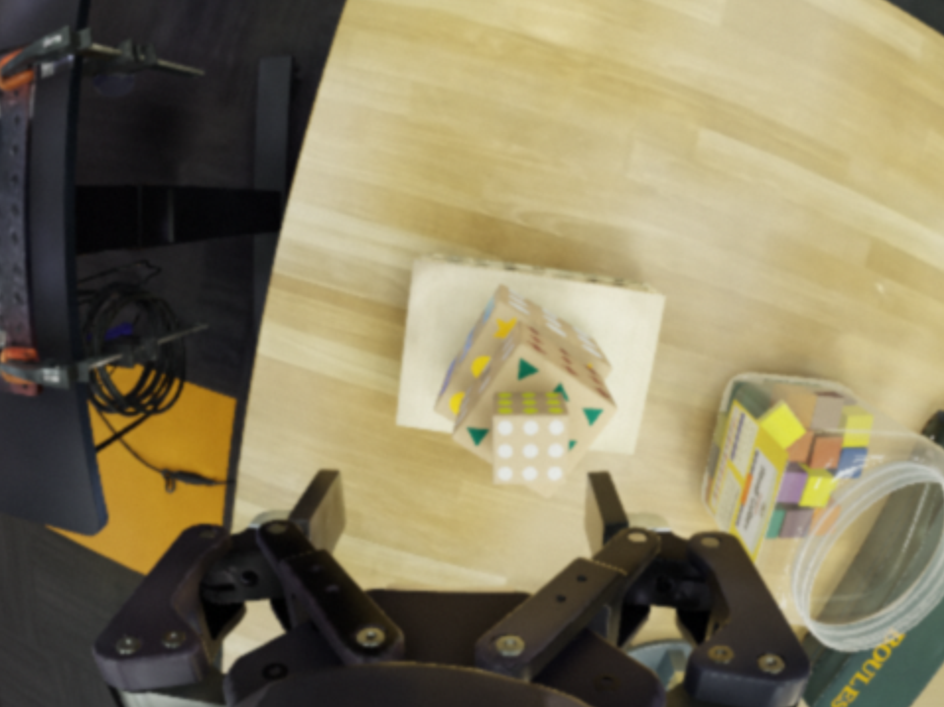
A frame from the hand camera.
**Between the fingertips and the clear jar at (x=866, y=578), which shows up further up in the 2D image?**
The fingertips.

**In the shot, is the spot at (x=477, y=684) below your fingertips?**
Yes.

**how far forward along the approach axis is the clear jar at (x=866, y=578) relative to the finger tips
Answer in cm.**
About 12.1 cm.

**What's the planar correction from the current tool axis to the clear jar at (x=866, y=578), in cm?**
27.6 cm right and 14.7 cm down.

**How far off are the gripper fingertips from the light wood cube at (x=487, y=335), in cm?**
About 11.6 cm.

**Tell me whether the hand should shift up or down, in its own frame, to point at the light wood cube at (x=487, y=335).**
Up.

